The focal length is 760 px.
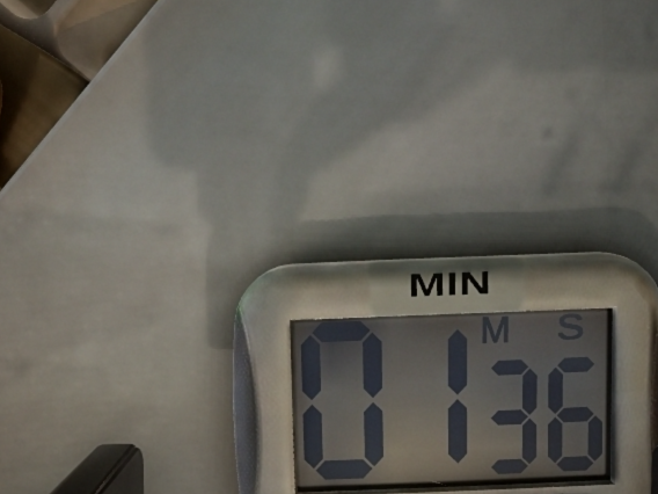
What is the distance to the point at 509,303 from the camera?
0.146 meters

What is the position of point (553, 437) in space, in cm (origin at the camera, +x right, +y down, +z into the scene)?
(4.4, 3.8, 14.9)

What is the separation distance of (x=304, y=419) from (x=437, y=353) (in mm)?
29

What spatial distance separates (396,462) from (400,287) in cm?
3.5

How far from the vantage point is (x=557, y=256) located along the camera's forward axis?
148 millimetres

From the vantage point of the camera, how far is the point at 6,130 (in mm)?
259

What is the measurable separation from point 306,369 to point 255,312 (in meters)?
0.015

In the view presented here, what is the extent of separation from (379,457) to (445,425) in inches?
0.57

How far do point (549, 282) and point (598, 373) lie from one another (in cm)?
2.1

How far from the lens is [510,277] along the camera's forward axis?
146 mm

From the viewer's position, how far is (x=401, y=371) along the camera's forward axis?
148mm

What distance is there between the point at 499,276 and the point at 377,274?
0.024m

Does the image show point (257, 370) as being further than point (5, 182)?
No

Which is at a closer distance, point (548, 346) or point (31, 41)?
point (548, 346)

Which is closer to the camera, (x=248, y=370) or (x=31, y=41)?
(x=248, y=370)

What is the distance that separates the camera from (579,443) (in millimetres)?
149

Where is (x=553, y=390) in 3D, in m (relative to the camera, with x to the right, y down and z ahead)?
(0.044, 0.028, 0.148)

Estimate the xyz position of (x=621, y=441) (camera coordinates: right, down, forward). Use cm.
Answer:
(5.7, 3.8, 14.8)

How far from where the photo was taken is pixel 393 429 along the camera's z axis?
14.9cm

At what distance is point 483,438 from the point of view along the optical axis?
0.149 m

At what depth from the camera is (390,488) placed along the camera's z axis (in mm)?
150
